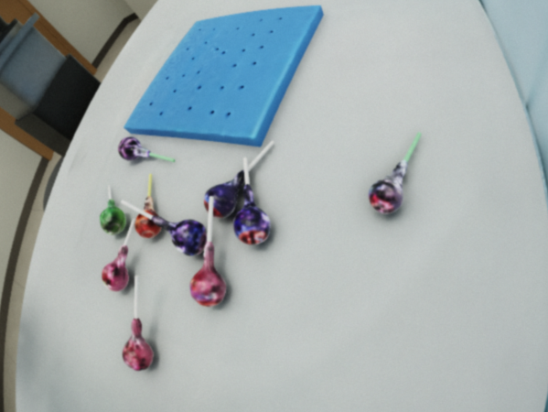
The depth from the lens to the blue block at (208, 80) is 0.30 m.
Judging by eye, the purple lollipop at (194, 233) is 0.22 m from the camera.
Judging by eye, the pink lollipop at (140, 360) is 0.20 m from the camera.
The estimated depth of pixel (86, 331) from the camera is 0.26 m.
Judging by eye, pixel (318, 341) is 0.18 m from the camera.
